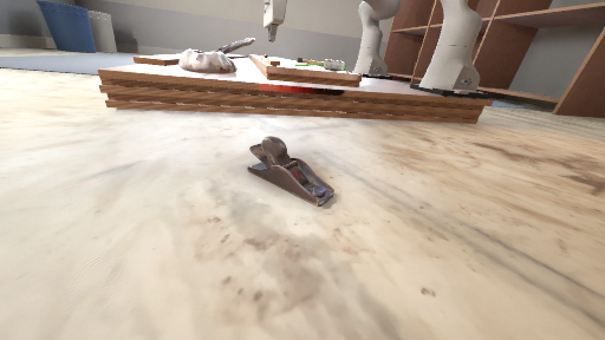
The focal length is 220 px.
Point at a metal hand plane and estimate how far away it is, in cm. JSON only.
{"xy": [286, 171], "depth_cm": 28.3}
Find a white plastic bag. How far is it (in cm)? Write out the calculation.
Location: (189, 60)
Edges: (216, 49), (221, 74)
Apparent span = sqrt((221 - 216)^2 + (74 - 49)^2) = 25 px
True span: about 7.3 cm
Distance = focal length * true span / apparent span = 220 * 7.3 / 25 = 64.2 cm
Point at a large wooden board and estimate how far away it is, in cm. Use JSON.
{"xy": [330, 74], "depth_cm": 67.4}
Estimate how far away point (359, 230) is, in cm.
24.0
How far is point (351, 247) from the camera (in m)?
0.22
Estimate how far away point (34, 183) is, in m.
0.26
